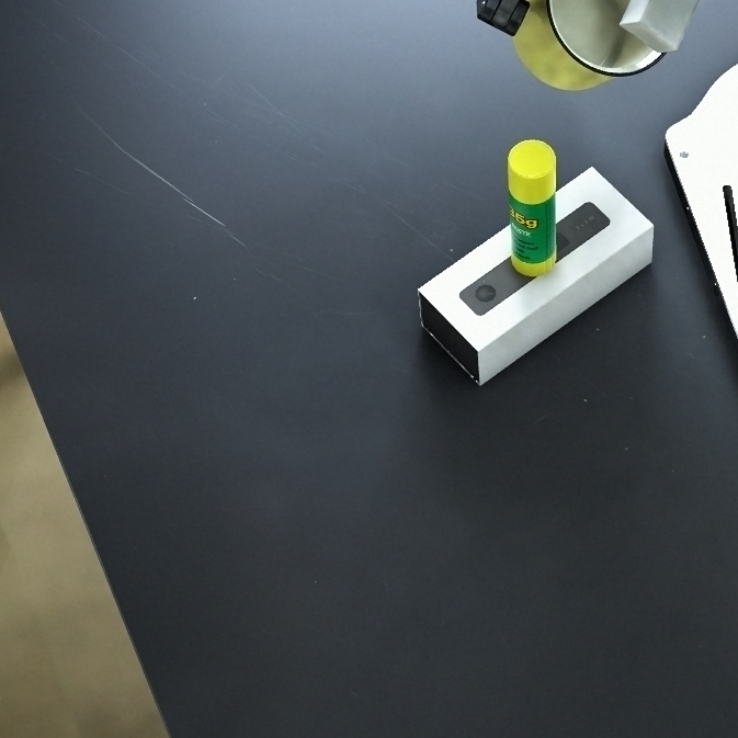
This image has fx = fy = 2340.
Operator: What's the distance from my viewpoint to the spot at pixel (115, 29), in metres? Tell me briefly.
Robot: 1.8 m from the camera.
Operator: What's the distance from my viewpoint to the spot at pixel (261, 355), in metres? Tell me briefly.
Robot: 1.6 m from the camera.
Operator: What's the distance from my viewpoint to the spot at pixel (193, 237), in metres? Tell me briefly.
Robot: 1.7 m from the camera.
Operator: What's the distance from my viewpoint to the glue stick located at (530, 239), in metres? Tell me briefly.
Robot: 1.5 m from the camera.
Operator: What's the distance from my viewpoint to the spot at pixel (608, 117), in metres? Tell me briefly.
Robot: 1.7 m from the camera.
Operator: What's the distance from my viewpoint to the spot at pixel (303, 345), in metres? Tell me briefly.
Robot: 1.6 m from the camera.
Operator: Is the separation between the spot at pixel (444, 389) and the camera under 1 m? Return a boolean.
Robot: false
